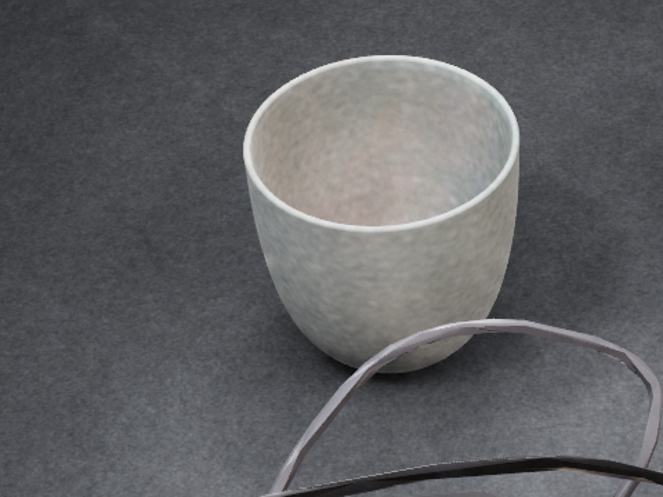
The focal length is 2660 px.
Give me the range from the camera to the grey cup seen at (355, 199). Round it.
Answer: approx. 109 cm
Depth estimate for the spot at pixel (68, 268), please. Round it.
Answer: approx. 112 cm
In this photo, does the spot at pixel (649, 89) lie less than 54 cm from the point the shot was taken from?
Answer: no
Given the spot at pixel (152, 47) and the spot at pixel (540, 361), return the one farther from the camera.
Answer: the spot at pixel (152, 47)
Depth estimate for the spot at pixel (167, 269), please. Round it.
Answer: approx. 111 cm
